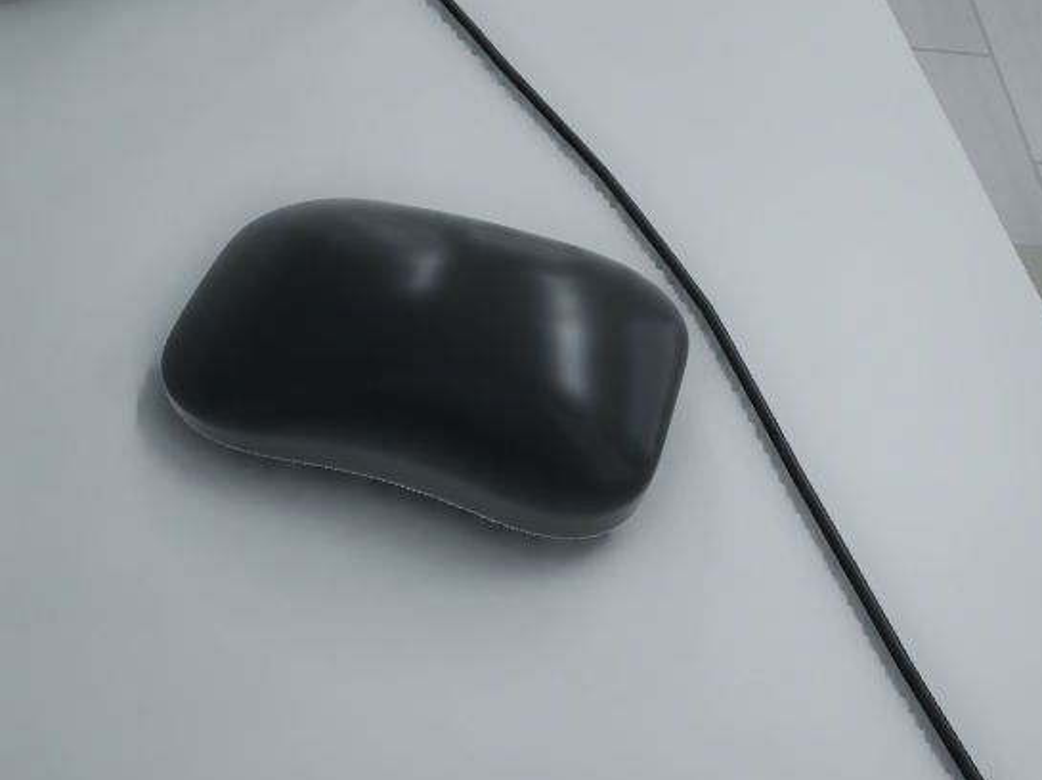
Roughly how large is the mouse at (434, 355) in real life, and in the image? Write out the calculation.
Actual size: about 10.2 cm
Edges: (197, 287), (670, 423)
Apparent size = sqrt((670 - 197)^2 + (423 - 287)^2) = 492 px
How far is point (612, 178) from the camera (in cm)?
25.6
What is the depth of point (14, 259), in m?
0.221
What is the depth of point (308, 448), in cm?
19.2
